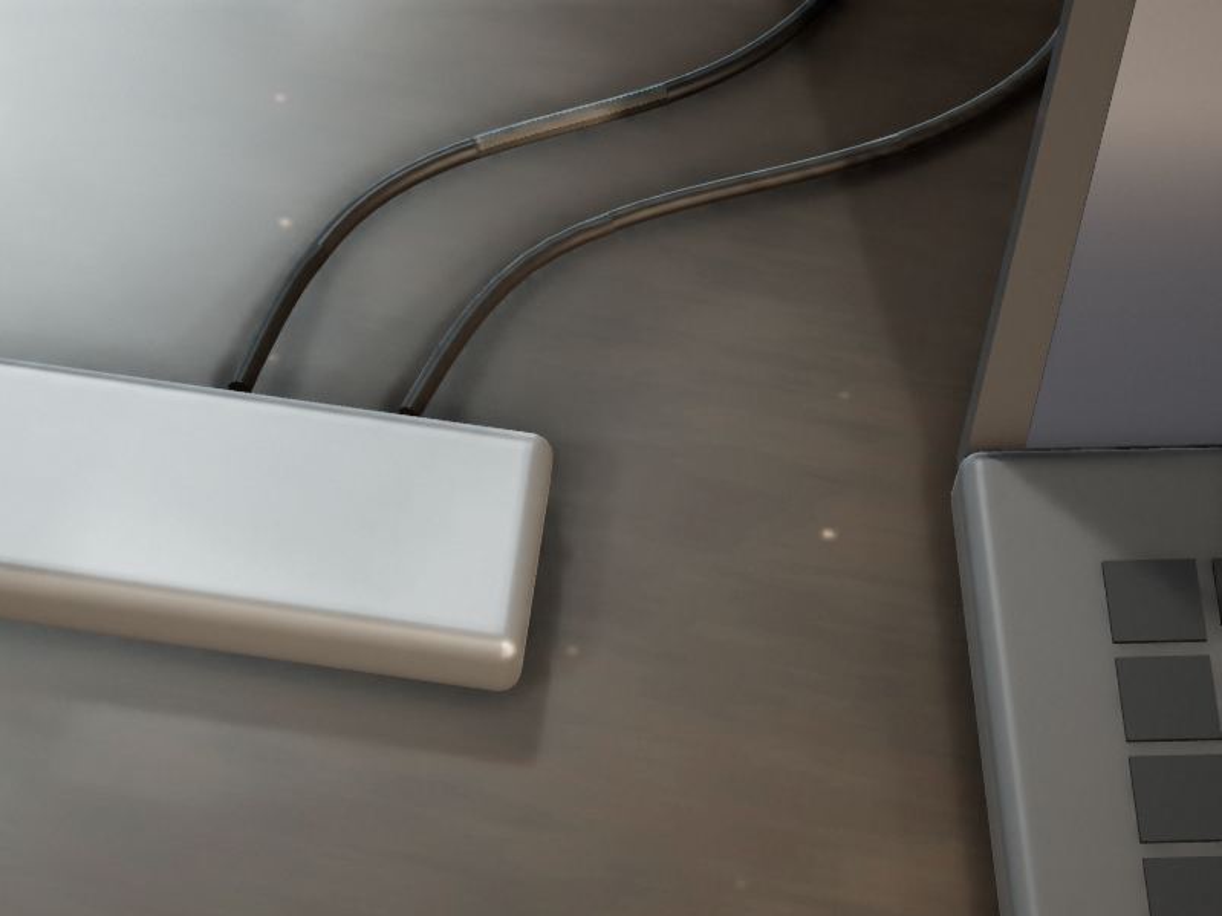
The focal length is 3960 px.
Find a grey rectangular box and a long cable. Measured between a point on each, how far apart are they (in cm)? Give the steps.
Grey rectangular box: at (441, 506), depth ≈ 67.7 cm
Long cable: at (568, 237), depth ≈ 71.8 cm
Difference across the image ≈ 5.5 cm
Depth difference = 71.8 - 67.7 = 4.1 cm
Total distance = √(difference across the image² + depth difference²) = √(5.5² + 4.1²) = 6.9 cm
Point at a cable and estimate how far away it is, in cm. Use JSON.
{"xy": [682, 84], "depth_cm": 73.5}
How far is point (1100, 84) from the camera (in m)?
0.65
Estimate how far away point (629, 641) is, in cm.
68.5
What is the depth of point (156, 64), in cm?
73.9
